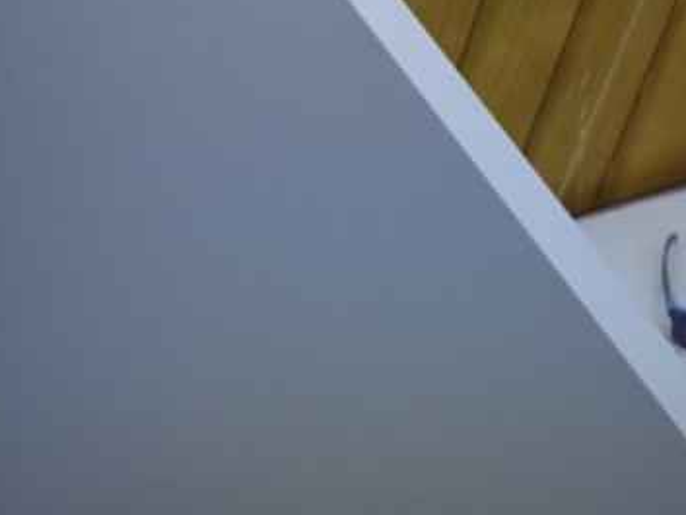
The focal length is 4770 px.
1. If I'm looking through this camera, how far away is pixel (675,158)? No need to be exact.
around 4.4 m
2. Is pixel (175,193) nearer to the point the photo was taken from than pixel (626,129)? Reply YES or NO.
YES
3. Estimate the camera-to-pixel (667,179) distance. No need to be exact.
around 4.4 m
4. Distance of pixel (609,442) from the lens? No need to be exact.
around 2.8 m
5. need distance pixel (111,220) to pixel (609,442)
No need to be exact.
around 0.6 m
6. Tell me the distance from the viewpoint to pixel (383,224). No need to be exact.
around 3.0 m
